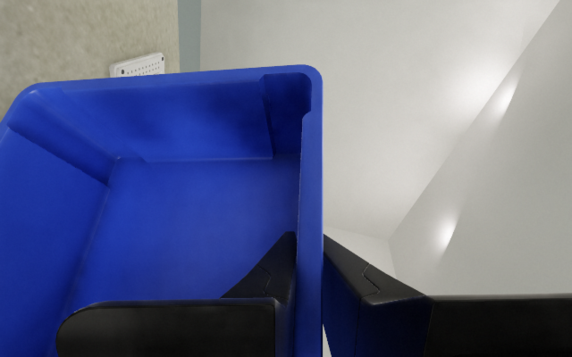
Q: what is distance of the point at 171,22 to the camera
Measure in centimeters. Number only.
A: 31
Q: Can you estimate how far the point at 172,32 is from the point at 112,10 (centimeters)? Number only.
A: 11
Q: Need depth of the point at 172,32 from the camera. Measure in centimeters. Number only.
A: 32
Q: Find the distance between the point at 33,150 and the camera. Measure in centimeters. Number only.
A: 13
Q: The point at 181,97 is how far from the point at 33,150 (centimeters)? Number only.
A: 8
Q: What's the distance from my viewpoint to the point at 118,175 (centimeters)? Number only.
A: 17
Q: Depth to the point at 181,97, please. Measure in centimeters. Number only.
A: 12
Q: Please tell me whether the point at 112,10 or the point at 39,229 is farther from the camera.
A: point at 112,10
